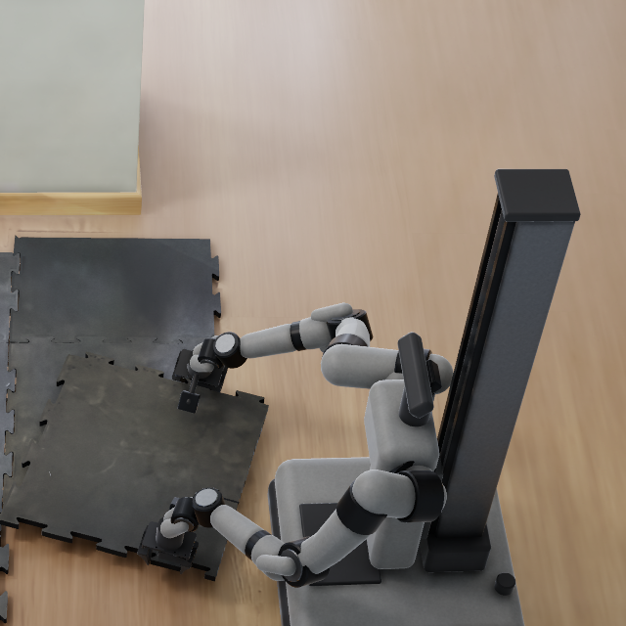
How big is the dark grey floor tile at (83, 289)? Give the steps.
True size ≈ 47.8 cm
Edge pixels: (11, 289), (212, 289)
Apparent size = 212 - 11 = 201 px
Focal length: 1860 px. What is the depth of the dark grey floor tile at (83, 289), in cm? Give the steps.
Depth = focal length * true size / apparent size = 1860 * 47.8 / 201 = 442.3 cm
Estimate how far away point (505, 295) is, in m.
3.211
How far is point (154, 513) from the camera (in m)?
4.009
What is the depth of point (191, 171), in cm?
478.4
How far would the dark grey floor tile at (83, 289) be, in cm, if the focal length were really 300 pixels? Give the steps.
Depth = focal length * true size / apparent size = 300 * 47.8 / 201 = 71.3 cm
